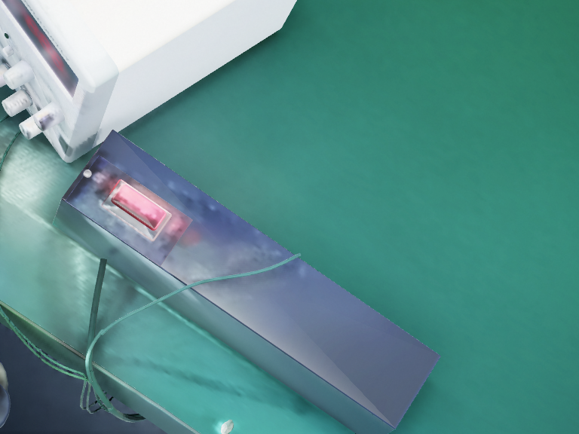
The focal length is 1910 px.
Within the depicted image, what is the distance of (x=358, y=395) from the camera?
3.818 feet

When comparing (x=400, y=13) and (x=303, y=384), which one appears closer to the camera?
(x=303, y=384)

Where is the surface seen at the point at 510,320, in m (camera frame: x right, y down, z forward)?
(0.146, 0.068, 1.261)

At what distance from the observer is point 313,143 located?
126.6 cm

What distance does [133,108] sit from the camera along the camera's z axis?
47.10 inches

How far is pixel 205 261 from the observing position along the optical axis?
1.167m

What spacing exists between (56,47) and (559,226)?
1.263ft

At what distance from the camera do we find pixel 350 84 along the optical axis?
1284mm

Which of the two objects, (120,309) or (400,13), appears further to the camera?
(400,13)

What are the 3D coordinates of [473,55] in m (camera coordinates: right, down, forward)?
(0.126, -0.111, 1.311)

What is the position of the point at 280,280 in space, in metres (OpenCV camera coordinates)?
(-0.005, 0.039, 1.174)

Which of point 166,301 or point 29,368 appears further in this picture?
point 29,368

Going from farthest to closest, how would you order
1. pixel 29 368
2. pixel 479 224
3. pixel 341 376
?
pixel 29 368, pixel 479 224, pixel 341 376

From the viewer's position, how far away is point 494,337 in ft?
4.117

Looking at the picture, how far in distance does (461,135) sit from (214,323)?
0.227 meters

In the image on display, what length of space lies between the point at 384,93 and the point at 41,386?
76.8 cm

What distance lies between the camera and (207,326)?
1.204 meters

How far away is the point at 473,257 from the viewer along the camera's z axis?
1.268m

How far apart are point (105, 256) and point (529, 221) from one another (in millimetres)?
290

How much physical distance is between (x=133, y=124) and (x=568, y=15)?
1.057 feet

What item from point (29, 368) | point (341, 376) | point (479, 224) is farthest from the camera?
point (29, 368)

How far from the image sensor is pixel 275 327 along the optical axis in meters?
1.165

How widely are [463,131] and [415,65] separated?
0.056 metres
